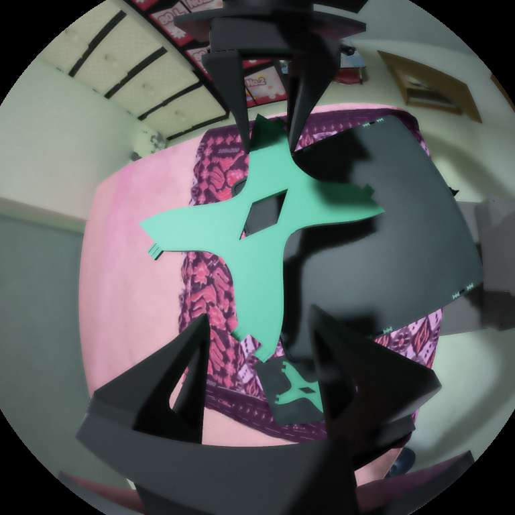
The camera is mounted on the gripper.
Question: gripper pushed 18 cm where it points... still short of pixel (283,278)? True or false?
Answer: False.

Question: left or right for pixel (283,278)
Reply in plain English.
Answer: Relative to the end effector, pixel (283,278) falls on the right.

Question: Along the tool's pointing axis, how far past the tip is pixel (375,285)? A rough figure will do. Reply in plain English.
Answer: Along the gripper's pointing direction, pixel (375,285) lies ahead of the fingertips by 4 cm.

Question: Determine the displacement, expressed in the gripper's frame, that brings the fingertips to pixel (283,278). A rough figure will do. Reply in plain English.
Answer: Measured from the fingertips in the gripper's frame, pixel (283,278) lies 3 cm to the right, 3 cm down and 8 cm forward.

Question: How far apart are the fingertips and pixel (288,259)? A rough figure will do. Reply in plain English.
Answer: The distance from the fingertips to pixel (288,259) is 9 cm.

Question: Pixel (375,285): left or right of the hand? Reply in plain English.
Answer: Pixel (375,285) lies to the gripper's right.

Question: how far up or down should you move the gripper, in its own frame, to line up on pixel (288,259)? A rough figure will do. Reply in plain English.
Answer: In the end effector's frame, the vertical correction needed to align with pixel (288,259) is 1 cm down.

